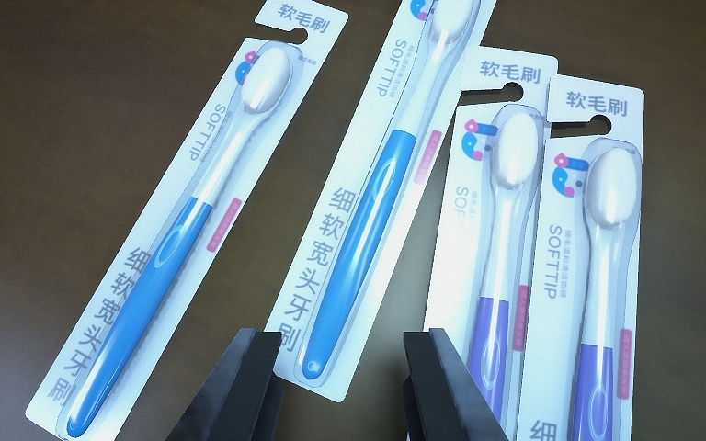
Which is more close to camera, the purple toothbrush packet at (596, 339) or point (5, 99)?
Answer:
The nearer one is the purple toothbrush packet at (596, 339).
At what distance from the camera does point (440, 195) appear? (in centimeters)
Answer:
21.1cm or so.
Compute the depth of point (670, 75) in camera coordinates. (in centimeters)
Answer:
21.3cm.
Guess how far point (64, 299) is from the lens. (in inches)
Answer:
It's 8.5in away.
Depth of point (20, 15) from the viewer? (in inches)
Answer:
Roughly 10.0in from the viewpoint.
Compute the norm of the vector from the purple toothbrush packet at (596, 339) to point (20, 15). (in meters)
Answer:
Approximately 0.311m.
